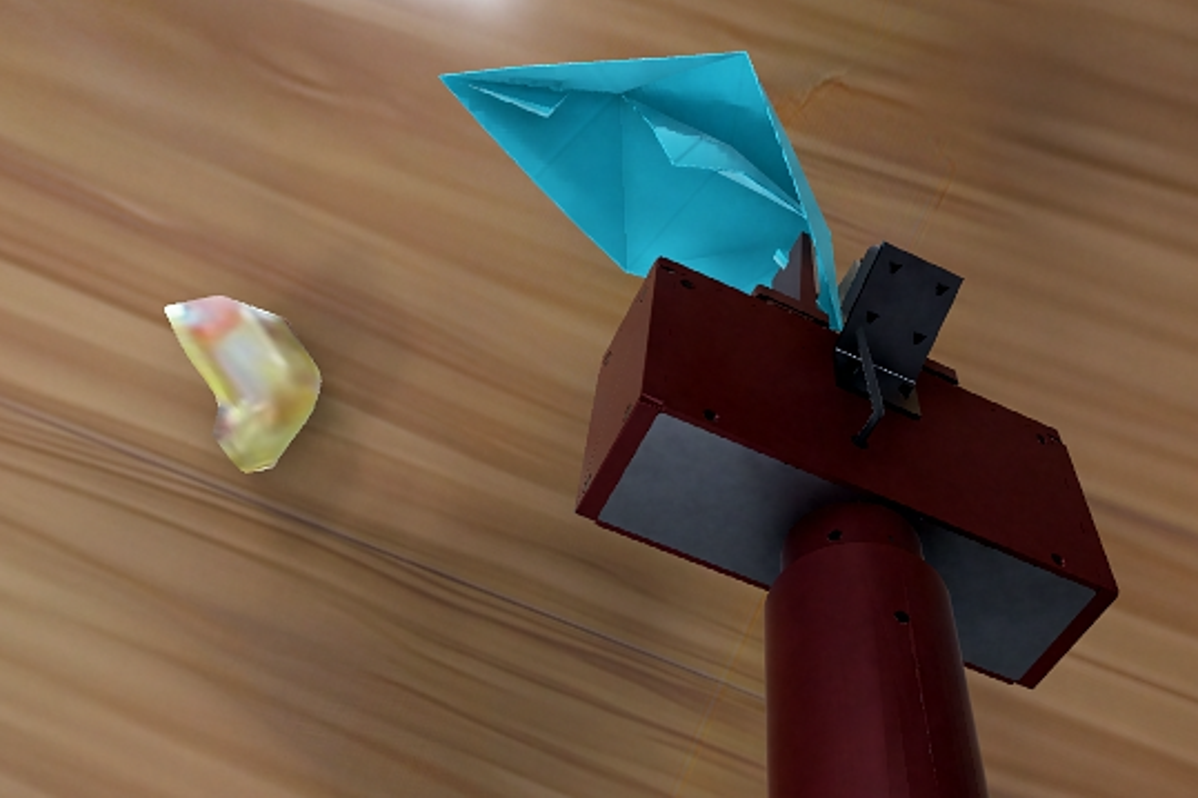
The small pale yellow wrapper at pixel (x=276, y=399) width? 42 mm
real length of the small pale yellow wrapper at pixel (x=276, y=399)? 71 mm
